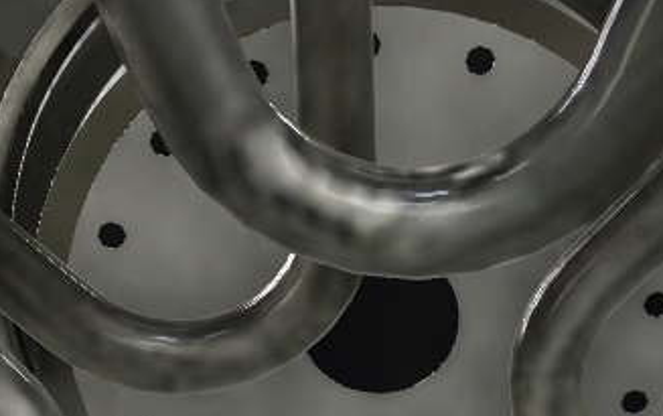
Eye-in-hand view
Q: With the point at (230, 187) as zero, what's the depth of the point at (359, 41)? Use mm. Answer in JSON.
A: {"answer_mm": 34}
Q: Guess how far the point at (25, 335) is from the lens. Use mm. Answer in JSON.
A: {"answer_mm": 176}
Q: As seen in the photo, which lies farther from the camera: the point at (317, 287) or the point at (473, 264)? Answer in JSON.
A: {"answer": "point at (317, 287)"}
